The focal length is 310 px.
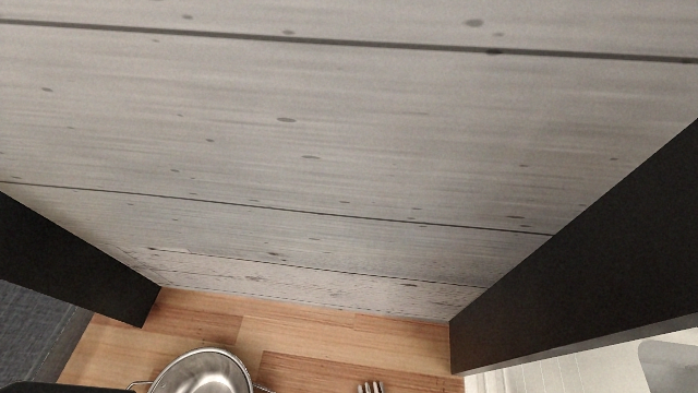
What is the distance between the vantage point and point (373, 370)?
12.09 inches

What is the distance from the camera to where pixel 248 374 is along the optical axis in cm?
27.9

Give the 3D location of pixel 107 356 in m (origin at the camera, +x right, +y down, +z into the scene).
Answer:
(-0.248, 0.164, 0.316)

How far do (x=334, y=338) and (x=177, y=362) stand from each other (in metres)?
0.149

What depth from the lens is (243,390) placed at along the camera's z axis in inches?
11.51

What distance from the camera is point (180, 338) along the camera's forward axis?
32.5 centimetres

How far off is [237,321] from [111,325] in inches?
5.32

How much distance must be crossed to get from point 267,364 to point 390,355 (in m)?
0.125

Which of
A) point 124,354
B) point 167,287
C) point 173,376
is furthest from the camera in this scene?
point 167,287

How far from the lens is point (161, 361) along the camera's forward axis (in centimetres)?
31.3

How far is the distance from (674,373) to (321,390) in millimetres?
447

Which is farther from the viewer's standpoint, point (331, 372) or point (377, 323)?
point (377, 323)

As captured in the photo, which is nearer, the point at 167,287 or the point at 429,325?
the point at 429,325

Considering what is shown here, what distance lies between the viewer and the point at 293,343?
322 mm

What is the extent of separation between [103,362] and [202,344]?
98 mm

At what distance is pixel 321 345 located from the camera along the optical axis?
320 mm

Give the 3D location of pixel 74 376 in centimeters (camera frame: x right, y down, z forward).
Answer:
(-27.3, 17.9, 30.7)

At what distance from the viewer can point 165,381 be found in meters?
0.284

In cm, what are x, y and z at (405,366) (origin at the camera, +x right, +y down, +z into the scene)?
(5.6, 17.0, 30.9)

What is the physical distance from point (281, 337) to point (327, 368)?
0.186ft

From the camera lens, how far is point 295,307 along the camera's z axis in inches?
13.45

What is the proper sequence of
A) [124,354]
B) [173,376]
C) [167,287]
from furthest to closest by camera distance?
1. [167,287]
2. [124,354]
3. [173,376]

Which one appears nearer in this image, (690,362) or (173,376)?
(173,376)
